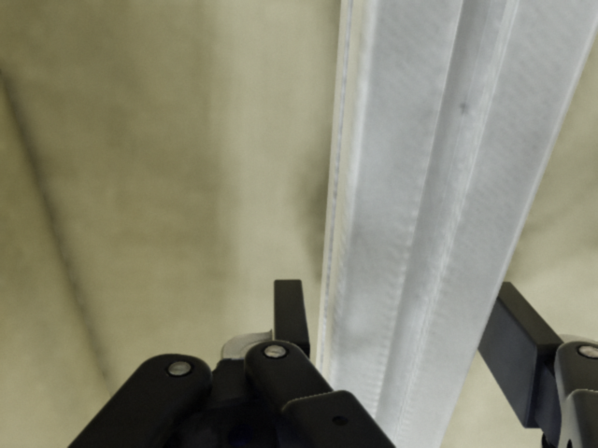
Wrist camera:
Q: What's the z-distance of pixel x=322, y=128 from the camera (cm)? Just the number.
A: 14.9
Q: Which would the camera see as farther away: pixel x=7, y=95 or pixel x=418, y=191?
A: pixel x=7, y=95
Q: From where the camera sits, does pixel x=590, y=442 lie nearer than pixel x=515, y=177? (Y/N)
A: Y
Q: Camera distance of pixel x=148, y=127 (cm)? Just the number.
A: 14.8
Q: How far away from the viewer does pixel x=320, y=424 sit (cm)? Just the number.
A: 9.1
